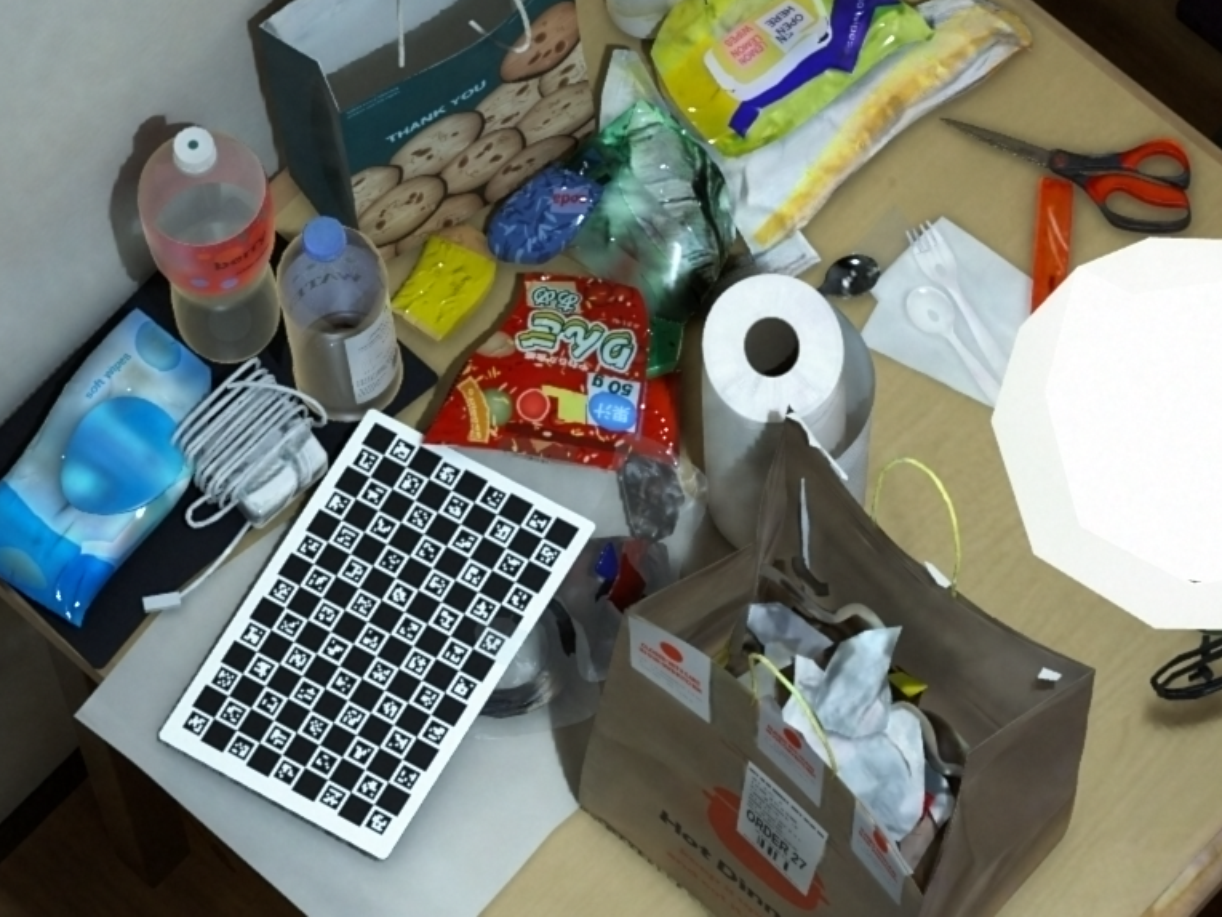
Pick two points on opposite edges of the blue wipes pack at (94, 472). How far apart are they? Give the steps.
Real size ≈ 22.8 cm
Opposite edges: (7, 580), (192, 353)
Apparent size = √((192 - 7)² + (580 - 353)²) = 293 px
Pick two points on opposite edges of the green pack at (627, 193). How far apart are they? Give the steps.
Real size ≈ 14.4 cm
Opposite edges: (570, 155), (725, 260)
Apparent size = √((725 - 570)² + (260 - 155)²) = 187 px
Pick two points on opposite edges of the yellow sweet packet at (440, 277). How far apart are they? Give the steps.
Real size ≈ 5.9 cm
Opposite edges: (417, 263), (482, 301)
Apparent size = √((482 - 417)² + (301 - 263)²) = 75 px
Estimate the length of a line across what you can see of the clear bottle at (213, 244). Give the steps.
Real size ≈ 9.2 cm
Opposite edges: (153, 258), (274, 231)
Apparent size = √((274 - 153)² + (258 - 231)²) = 124 px
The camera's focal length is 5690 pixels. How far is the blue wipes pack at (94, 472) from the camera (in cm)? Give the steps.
Distance from the camera = focal length · real size / apparent size = 5690 · 22.8 / 293 = 442.8 cm
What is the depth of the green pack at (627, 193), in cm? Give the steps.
Distance from the camera = focal length · real size / apparent size = 5690 · 14.4 / 187 = 438.2 cm
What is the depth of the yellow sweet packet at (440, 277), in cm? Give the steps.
Distance from the camera = focal length · real size / apparent size = 5690 · 5.9 / 75 = 447.6 cm
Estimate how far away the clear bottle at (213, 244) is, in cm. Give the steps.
Distance from the camera = focal length · real size / apparent size = 5690 · 9.2 / 124 = 422.2 cm
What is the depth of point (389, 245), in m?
4.383
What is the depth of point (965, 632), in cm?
396.9
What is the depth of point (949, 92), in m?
4.428
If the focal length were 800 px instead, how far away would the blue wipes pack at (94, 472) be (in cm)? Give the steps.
Distance from the camera = focal length · real size / apparent size = 800 · 22.8 / 293 = 62.3 cm
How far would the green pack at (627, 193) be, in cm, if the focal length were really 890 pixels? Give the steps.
Distance from the camera = focal length · real size / apparent size = 890 · 14.4 / 187 = 68.5 cm
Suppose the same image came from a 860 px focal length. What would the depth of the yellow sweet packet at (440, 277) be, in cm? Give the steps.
Distance from the camera = focal length · real size / apparent size = 860 · 5.9 / 75 = 67.7 cm
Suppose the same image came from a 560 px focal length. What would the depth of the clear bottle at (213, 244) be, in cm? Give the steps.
Distance from the camera = focal length · real size / apparent size = 560 · 9.2 / 124 = 41.5 cm
